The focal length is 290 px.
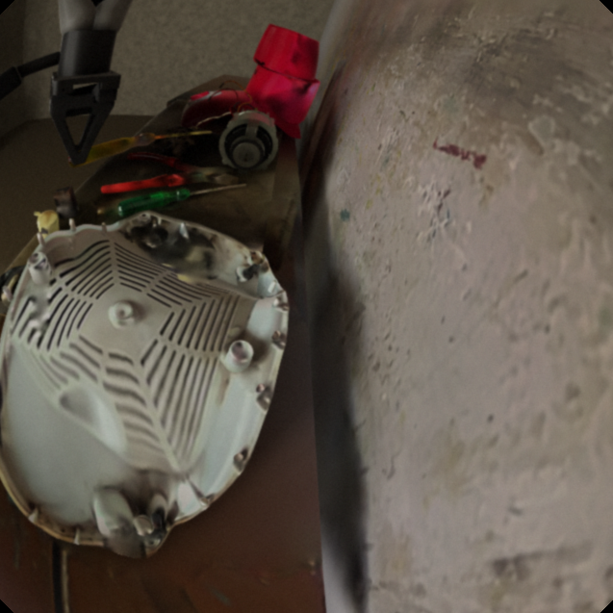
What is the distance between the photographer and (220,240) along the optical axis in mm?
323

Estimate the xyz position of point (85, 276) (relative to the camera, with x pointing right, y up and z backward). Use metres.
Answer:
(-0.188, 0.025, -0.199)

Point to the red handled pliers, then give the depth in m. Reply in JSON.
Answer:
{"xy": [176, 179], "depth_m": 0.388}

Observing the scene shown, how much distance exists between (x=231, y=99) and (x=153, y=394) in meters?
0.659

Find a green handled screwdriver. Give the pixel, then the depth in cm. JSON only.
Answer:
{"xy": [166, 197], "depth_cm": 34.9}

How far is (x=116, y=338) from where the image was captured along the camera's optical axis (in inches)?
7.05

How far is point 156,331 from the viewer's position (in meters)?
0.198

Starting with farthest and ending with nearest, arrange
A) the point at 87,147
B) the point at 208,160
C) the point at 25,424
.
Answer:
the point at 208,160 → the point at 87,147 → the point at 25,424

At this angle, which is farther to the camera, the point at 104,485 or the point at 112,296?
the point at 112,296

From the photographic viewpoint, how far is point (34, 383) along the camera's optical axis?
14.4 cm

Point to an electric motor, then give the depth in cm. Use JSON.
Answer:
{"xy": [242, 135], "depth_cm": 41.5}

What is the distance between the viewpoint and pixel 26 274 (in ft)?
0.527

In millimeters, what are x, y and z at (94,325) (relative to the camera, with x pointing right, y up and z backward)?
(-157, -14, -177)

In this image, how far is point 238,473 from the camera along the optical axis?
0.500ft

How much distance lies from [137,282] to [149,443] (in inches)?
5.17

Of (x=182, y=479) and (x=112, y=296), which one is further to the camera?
(x=112, y=296)

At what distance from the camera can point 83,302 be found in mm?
182

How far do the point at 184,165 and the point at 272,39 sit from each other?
387 millimetres

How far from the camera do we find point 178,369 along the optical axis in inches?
7.54

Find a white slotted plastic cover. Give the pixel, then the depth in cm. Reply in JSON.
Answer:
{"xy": [182, 355], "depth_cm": 19.8}

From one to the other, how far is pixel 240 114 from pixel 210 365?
1.553 ft

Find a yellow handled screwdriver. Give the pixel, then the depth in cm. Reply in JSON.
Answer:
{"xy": [97, 150], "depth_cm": 23.2}
